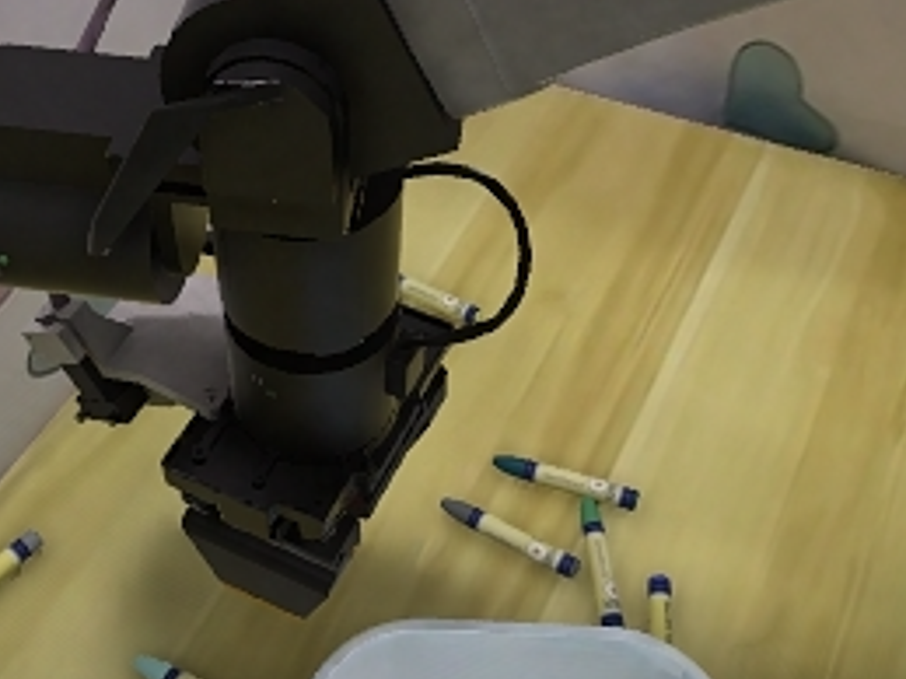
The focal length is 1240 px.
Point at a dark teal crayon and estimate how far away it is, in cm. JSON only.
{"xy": [508, 463], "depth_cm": 60.7}
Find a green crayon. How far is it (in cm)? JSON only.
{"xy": [606, 600], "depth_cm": 55.3}
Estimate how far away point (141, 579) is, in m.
0.586
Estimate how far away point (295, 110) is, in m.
0.278
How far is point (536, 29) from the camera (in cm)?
27.6
